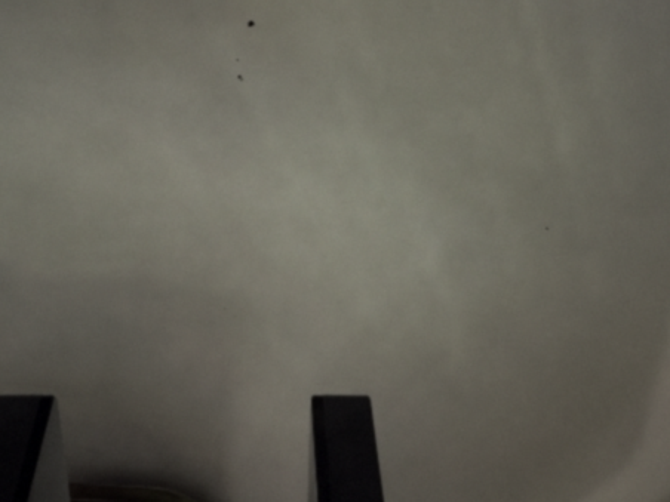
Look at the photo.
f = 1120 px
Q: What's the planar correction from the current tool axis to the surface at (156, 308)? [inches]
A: Left by 0.5 inches / down by 1.8 inches.
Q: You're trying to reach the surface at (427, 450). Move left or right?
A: Right.
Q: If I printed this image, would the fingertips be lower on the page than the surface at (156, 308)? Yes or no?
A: Yes.
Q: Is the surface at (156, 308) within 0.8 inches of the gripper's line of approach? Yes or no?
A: No.
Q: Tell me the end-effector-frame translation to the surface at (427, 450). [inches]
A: Right by 1.8 inches / down by 3.4 inches / forward by 3.6 inches.
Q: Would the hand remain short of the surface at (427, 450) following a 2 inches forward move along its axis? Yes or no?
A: Yes.
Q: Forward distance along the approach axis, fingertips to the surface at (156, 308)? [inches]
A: 3.5 inches.
